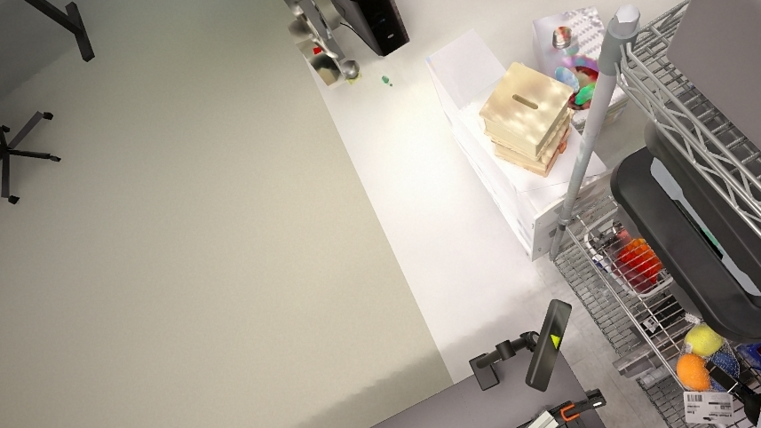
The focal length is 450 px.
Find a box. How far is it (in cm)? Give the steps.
Pixel: (520, 116)
Opposite edges: (506, 146), (545, 74)
Size in pixels = sqrt((545 - 506)^2 + (146 - 74)^2) = 82 px
Real size: about 20.1 cm
Depth = focal length * real size / size in pixels = 450 * 20.1 / 82 = 110.3 cm
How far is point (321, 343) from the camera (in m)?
2.127
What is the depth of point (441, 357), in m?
1.970
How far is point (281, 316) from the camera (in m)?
2.221
